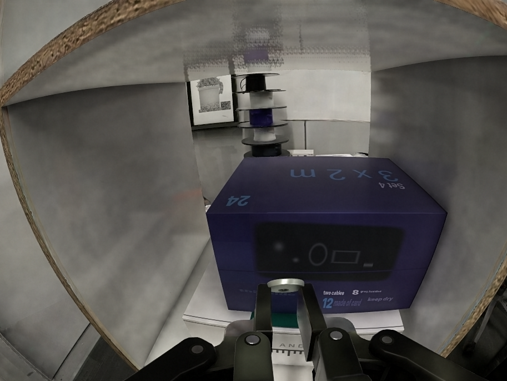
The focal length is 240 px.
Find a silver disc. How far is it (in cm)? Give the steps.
Location: (290, 286)
Edges: (267, 285), (304, 285)
Span in pixels = 304 - 267 = 37 px
True span ≈ 1.8 cm
Depth = focal length * true span / span in pixels = 240 * 1.8 / 37 = 11.7 cm
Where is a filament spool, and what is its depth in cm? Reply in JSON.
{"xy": [263, 97], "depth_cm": 83.1}
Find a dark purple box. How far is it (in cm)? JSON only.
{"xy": [360, 233], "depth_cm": 15.6}
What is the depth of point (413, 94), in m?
0.17
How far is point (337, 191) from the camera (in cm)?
17.9
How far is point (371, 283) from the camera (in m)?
0.18
